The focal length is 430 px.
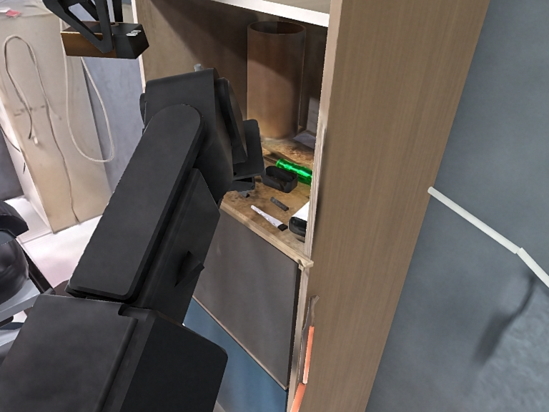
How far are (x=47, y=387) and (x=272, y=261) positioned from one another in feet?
1.319

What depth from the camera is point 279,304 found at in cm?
63.3

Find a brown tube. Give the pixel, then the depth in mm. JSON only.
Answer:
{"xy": [274, 81], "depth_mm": 766}

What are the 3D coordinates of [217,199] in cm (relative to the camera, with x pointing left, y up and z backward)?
(4.6, 0.6, -34.9)

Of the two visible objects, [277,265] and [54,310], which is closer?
[54,310]

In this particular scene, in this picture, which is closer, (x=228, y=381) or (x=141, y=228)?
(x=141, y=228)

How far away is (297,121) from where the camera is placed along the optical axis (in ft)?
2.777

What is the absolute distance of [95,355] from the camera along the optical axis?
212 millimetres

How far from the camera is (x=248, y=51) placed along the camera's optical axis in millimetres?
771

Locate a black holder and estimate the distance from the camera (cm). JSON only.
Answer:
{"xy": [279, 182], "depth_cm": 67.9}

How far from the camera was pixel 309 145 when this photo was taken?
2.713ft

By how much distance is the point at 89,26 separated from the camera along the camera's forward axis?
0.539m

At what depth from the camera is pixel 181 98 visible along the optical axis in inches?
13.25

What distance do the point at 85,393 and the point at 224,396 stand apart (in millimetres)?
850

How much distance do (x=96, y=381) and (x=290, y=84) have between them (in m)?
0.660

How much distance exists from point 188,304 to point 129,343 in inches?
3.68

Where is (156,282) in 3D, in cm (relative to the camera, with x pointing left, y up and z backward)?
(7.1, -4.6, -25.5)

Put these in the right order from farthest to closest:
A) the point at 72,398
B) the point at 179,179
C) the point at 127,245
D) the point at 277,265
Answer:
the point at 277,265 → the point at 179,179 → the point at 127,245 → the point at 72,398

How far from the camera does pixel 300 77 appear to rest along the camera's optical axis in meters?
0.792
